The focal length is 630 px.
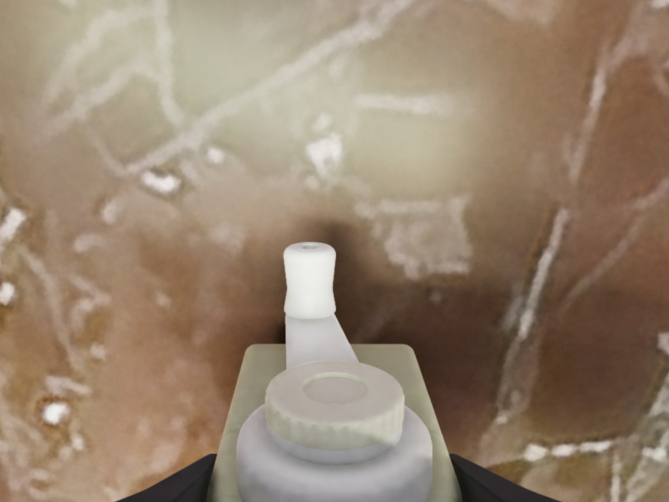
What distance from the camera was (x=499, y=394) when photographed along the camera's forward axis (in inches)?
8.04

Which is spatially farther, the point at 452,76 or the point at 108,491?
the point at 108,491

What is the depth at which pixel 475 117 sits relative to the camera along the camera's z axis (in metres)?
0.182

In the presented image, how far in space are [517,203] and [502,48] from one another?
0.045 m

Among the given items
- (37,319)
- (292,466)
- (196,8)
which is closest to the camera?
(292,466)

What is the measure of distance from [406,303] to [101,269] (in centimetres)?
9.5

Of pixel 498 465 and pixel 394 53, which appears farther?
pixel 498 465

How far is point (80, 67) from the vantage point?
0.177m

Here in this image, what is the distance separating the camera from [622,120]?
0.599 ft

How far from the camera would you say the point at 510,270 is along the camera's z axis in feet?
0.635

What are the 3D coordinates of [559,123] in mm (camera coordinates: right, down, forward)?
(65, -37, 182)

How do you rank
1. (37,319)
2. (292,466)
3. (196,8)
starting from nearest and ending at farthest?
1. (292,466)
2. (196,8)
3. (37,319)

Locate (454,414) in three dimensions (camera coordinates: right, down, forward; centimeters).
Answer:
(3.9, 5.3, 20.6)

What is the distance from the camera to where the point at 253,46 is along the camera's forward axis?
0.577 ft

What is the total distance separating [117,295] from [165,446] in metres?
0.054

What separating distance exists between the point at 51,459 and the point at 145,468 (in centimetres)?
3.2

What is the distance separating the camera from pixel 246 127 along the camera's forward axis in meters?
0.182

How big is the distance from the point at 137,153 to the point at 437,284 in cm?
9.9

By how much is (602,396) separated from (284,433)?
0.454 ft

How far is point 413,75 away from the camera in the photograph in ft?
0.586

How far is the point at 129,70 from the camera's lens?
177 mm

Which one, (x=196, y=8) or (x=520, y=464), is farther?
(x=520, y=464)

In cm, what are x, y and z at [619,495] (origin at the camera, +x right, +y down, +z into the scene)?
(9.6, 8.2, 21.4)
